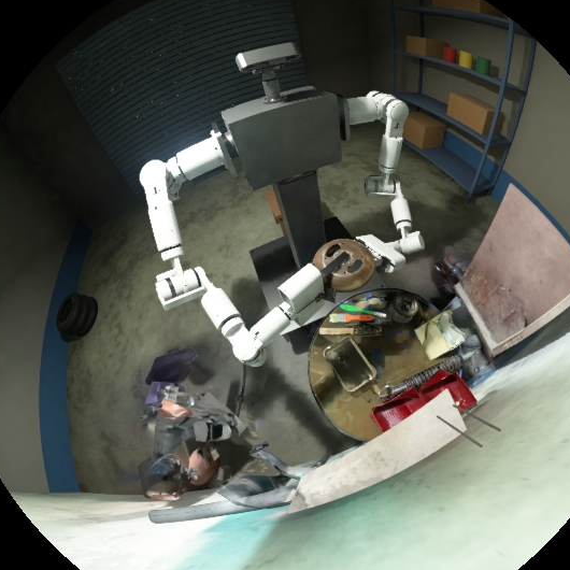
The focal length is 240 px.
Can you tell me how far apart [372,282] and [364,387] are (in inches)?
22.22

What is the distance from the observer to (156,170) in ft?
1.80

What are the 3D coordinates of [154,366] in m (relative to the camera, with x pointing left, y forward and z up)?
(0.849, 1.337, -0.509)

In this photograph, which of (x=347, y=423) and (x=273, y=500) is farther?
(x=347, y=423)

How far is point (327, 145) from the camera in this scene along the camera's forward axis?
635 mm

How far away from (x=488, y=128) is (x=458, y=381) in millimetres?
1930

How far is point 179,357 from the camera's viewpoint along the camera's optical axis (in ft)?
4.48

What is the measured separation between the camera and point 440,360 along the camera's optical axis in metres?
0.70

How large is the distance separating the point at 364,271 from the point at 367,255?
4.9cm

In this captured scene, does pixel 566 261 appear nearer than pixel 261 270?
Yes

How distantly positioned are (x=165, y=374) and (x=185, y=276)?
39.30 inches

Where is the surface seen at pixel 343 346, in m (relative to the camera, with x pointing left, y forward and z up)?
(-0.204, 0.806, -0.216)

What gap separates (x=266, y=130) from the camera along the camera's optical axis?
1.797 feet

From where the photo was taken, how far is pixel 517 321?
1.741 feet

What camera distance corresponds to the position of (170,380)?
1291mm

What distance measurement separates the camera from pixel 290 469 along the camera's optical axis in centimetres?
56.7
